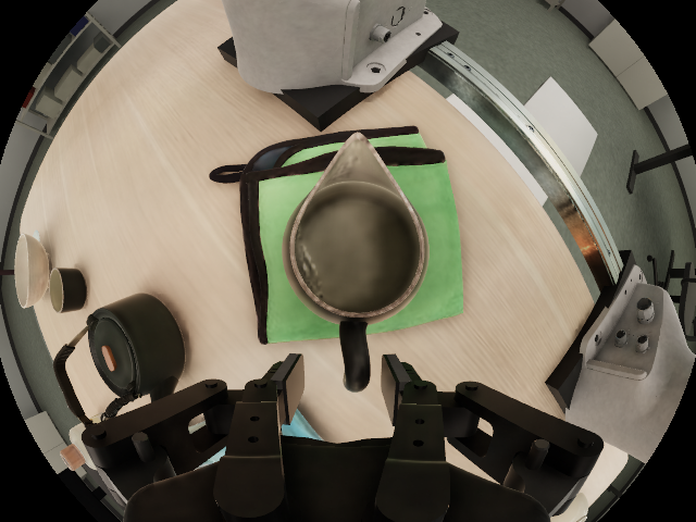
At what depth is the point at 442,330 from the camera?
0.187m

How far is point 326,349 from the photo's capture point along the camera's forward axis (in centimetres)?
18.7

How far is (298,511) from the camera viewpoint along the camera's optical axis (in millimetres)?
27

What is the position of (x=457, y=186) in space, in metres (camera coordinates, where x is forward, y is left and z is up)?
(0.190, -0.092, 0.063)

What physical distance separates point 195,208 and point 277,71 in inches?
5.39

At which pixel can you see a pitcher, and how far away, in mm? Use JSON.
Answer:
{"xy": [347, 228], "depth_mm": 172}

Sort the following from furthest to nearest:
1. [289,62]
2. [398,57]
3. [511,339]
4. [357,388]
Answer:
[511,339] → [398,57] → [289,62] → [357,388]

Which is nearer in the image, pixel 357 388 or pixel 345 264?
pixel 357 388

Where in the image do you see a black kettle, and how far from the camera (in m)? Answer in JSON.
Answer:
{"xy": [132, 312], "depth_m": 0.141}

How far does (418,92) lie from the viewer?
193 millimetres

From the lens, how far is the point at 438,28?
16.9cm

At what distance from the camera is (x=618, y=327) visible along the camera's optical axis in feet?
0.485

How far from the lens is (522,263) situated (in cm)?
18.8

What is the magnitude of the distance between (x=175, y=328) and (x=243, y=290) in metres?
0.073

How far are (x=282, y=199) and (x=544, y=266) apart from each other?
0.800 ft

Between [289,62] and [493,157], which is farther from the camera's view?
[493,157]

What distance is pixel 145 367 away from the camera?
5.12 inches

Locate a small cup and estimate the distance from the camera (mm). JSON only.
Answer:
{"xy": [75, 296], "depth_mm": 167}

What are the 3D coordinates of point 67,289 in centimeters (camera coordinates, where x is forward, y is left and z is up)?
(15.5, 32.8, -3.4)

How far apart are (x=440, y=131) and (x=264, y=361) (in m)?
0.252
